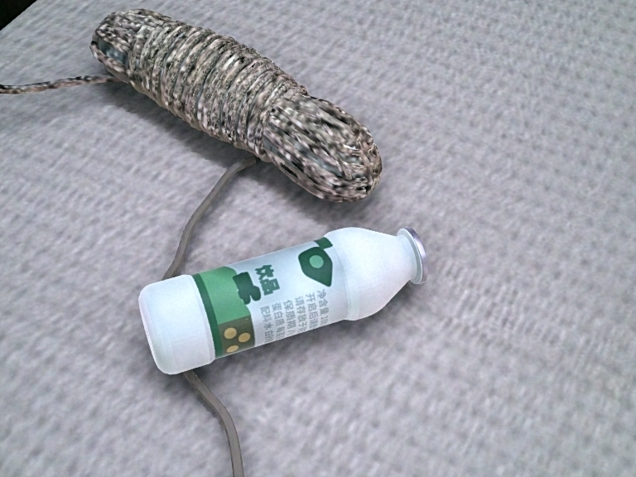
the thin cord @ (172,267) distance to camera	38.7 cm
closer: the camouflage rope @ (338,147) or pixel (117,95)	the camouflage rope @ (338,147)
farther of pixel (291,190) and pixel (604,377)	pixel (291,190)
sensor-to-pixel (211,458) distance	34.1 cm
pixel (117,433) or pixel (474,118) in front	pixel (117,433)
